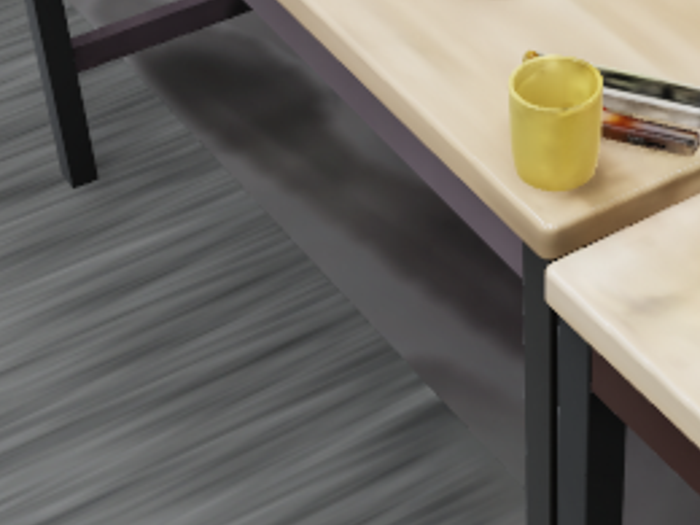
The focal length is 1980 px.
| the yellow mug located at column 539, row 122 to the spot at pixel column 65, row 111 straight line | 165 cm. |
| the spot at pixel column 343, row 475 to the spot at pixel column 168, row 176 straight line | 78 cm. |
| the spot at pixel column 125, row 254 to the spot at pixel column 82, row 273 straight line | 8 cm. |
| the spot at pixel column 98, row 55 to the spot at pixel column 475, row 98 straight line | 144 cm. |
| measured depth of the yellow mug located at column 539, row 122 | 181 cm. |
